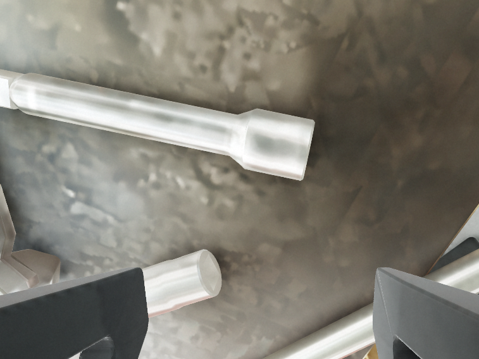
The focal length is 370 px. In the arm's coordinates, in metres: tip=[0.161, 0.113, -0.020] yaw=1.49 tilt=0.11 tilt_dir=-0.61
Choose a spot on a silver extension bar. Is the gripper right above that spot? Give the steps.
Silver extension bar: at (271, 136)
Going straight down, the gripper lands at: (284, 177)
Gap right in the image ≈ -0.003 m
Gap up in the image ≈ 0.018 m
Image right, in the arm's axes = (cos(yaw), sin(yaw)) = (cos(1.49), sin(1.49)) = (0.081, 0.997)
Image up, in the arm's axes = (-sin(yaw), cos(yaw)) = (-0.997, 0.081)
Move = gap right * image right + gap up * image up = -0.003 * (0.081, 0.997) + 0.018 * (-0.997, 0.081) = (-0.018, -0.002) m
Target = tip + move = (0.161, 0.113) + (-0.018, -0.002) = (0.143, 0.111) m
Length of the move = sqrt((-0.018)^2 + (-0.002)^2) = 0.018 m
Lined up (within 0.02 m)? 0.018 < 0.02, so yes
